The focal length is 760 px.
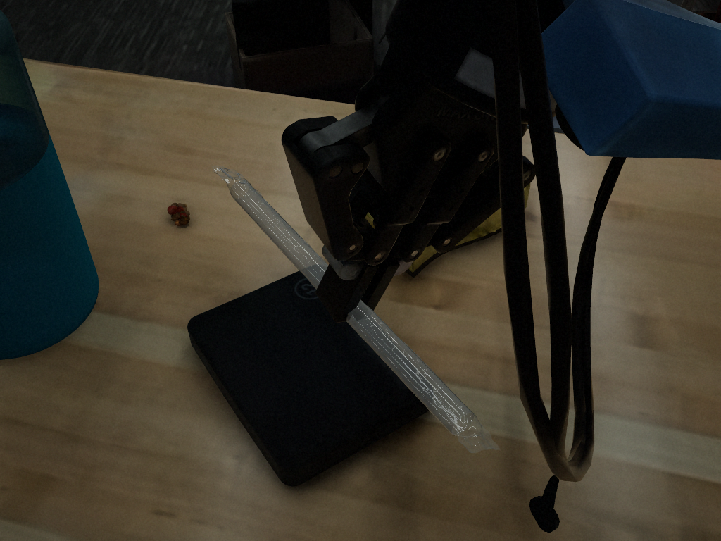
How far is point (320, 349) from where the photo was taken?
0.41 meters

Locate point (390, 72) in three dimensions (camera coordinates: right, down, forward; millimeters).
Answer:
(11, -72, 280)

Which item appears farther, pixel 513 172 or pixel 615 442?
pixel 615 442

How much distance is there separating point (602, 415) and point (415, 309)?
122 millimetres

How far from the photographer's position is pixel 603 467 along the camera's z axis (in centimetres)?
38.1

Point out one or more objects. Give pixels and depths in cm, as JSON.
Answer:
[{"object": "clear wrapped utensil", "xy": [384, 335], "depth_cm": 34.3}]

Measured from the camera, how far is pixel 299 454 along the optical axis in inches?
14.36

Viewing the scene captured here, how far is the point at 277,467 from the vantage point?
0.37m

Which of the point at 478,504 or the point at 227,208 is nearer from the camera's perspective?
the point at 478,504

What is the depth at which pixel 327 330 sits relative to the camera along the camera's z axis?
0.42 meters

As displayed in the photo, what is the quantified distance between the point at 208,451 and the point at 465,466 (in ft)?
0.43

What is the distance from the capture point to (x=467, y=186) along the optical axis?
0.32 m

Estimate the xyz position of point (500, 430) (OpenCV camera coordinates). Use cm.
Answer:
(7.3, 8.3, 39.7)

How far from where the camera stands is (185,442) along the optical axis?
39.3 centimetres

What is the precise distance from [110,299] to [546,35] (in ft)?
1.12

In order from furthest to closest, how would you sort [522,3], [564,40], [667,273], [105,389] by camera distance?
1. [667,273]
2. [105,389]
3. [564,40]
4. [522,3]

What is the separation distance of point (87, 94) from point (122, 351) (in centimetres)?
29.2

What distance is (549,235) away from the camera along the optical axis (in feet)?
0.52
